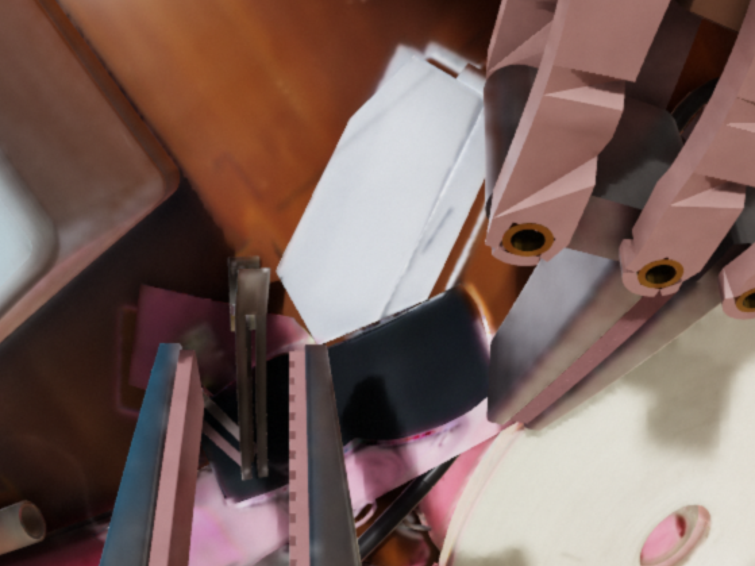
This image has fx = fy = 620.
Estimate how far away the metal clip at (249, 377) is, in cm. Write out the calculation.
Real span ≈ 6.0 cm
Endpoints: (249, 256), (249, 479)
Span in the image = 479 − 256 = 223 px
Depth = focal length × real span ÷ span in the image = 620 × 6.0 ÷ 223 = 16.7 cm
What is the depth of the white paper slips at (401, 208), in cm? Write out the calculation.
Real span ≈ 4.0 cm
Endpoints: (324, 170), (457, 235)
Span in the image = √((457 − 324)² + (235 − 170)²) = 148 px
Depth = focal length × real span ÷ span in the image = 620 × 4.0 ÷ 148 = 16.8 cm
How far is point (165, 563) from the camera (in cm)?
8.4
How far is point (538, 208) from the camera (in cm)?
6.1
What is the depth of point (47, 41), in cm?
12.0
